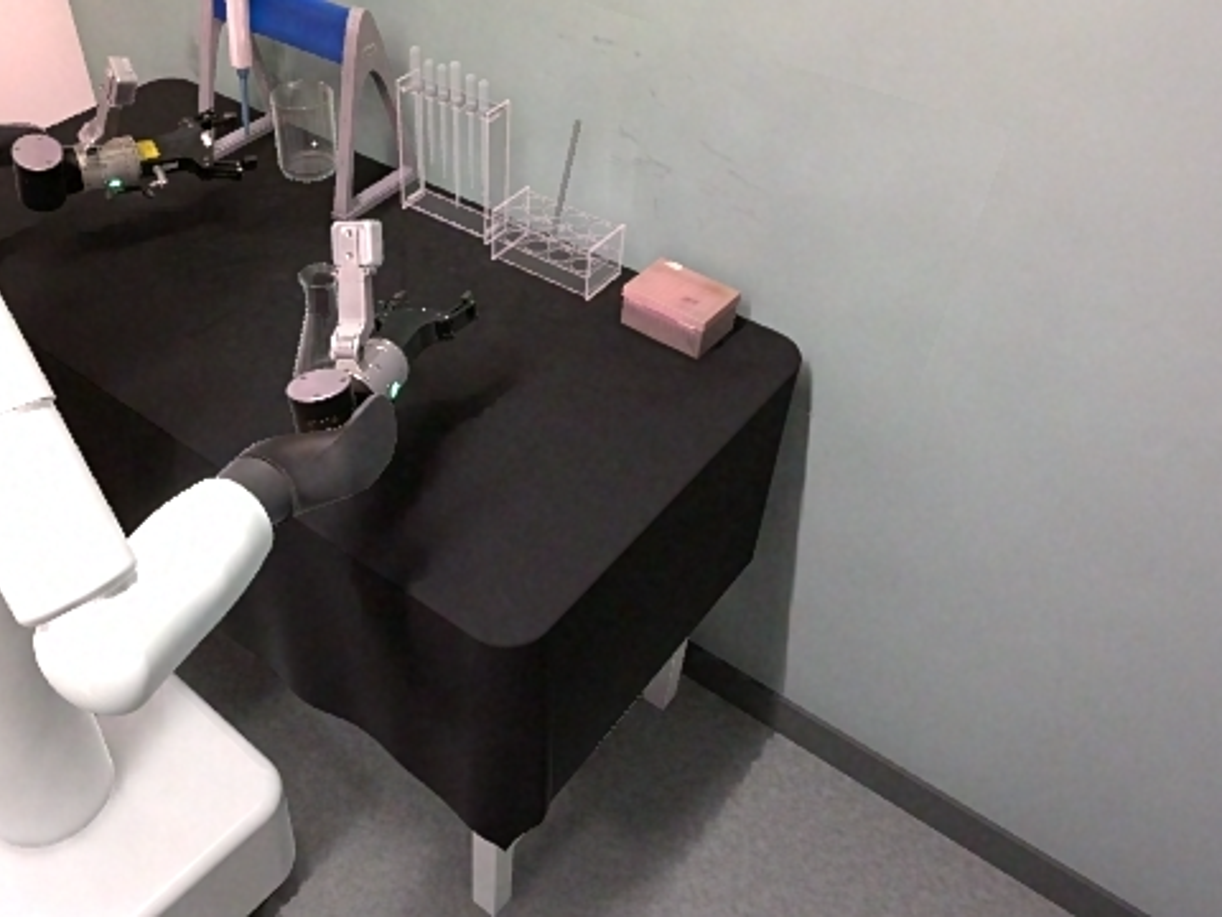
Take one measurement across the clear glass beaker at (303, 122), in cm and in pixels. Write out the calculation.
Physical size ≈ 14.5 cm
Edge pixels: (300, 81), (308, 180)
Apparent size = √((308 − 300)² + (180 − 81)²) = 99 px
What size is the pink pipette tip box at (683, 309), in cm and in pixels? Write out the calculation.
Physical size ≈ 13.9 cm
Edge pixels: (626, 284), (730, 330)
Apparent size = √((730 − 626)² + (330 − 284)²) = 114 px
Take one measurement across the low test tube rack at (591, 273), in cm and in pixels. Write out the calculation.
Physical size ≈ 18.1 cm
Edge pixels: (491, 217), (620, 268)
Apparent size = √((620 − 491)² + (268 − 217)²) = 139 px
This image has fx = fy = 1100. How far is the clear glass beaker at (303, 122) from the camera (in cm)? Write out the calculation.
Distance from the camera = focal length × physical size / apparent size = 1100 × 14.5 / 99 = 161.1 cm
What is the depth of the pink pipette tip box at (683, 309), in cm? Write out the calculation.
Distance from the camera = focal length × physical size / apparent size = 1100 × 13.9 / 114 = 134.1 cm
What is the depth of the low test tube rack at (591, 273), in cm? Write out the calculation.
Distance from the camera = focal length × physical size / apparent size = 1100 × 18.1 / 139 = 143.2 cm
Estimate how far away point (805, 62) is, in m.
1.150
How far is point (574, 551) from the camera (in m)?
1.111
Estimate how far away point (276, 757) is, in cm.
178.2
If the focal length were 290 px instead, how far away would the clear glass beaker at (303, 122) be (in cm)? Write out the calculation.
Distance from the camera = focal length × physical size / apparent size = 290 × 14.5 / 99 = 42.5 cm
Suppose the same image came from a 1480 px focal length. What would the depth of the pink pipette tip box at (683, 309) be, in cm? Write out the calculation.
Distance from the camera = focal length × physical size / apparent size = 1480 × 13.9 / 114 = 180.5 cm
